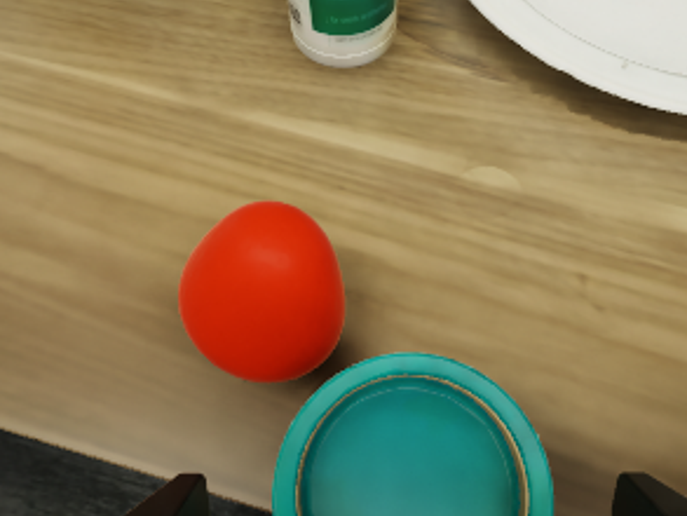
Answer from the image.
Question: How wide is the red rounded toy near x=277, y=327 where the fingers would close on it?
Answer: Looks like 4.2 cm.

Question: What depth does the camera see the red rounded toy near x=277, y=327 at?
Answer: Roughly 12.0 cm from the viewpoint.

